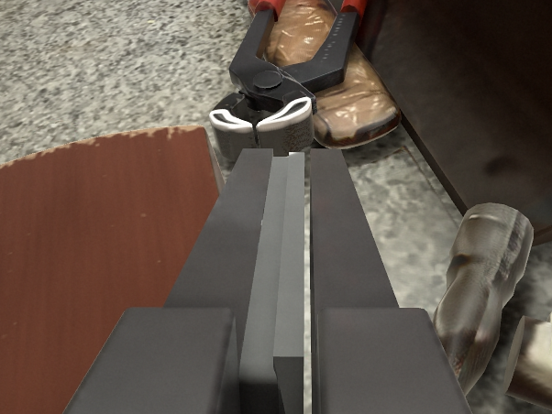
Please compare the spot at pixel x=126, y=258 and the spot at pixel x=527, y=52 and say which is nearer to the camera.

The spot at pixel x=126, y=258.

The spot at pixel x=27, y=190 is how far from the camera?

14.8 centimetres.

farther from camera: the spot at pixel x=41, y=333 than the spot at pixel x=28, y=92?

No.

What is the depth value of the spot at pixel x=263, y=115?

26.4 centimetres.

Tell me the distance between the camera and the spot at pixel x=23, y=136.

27.4 centimetres.

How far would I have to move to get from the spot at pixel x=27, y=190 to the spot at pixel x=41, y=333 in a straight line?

4.6 centimetres.

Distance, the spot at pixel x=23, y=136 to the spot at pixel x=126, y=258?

17.6 centimetres.

